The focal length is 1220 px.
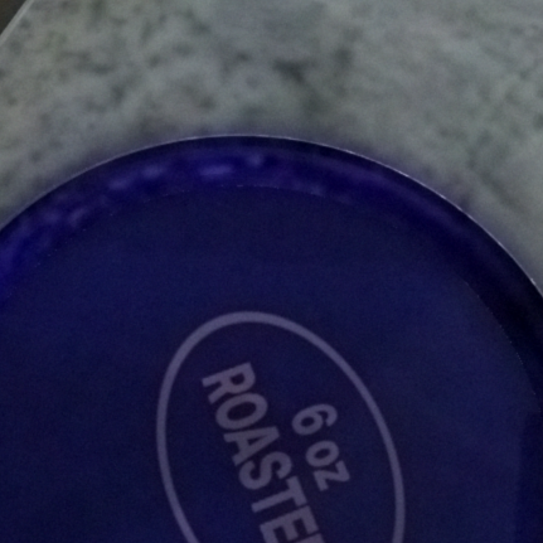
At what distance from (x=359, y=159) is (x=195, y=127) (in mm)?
24

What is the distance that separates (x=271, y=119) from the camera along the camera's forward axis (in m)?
0.17

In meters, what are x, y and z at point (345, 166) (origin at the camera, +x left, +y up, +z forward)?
(-0.010, 0.014, 0.162)

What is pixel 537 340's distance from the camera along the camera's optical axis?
0.513ft

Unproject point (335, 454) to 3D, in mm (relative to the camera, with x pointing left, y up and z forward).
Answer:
(-8, -22, 150)

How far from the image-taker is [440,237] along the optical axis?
0.16 metres

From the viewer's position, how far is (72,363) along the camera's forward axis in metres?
0.15

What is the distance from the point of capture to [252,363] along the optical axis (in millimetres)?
153

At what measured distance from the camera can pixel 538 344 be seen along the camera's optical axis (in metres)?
0.16

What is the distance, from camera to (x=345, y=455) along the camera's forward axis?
0.493ft

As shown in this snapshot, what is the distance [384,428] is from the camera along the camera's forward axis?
0.15 meters

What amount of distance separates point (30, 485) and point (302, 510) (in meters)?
0.03

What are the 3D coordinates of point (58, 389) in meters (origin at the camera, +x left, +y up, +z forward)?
(0.026, -0.014, 0.149)

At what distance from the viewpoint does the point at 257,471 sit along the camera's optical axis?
0.15 meters
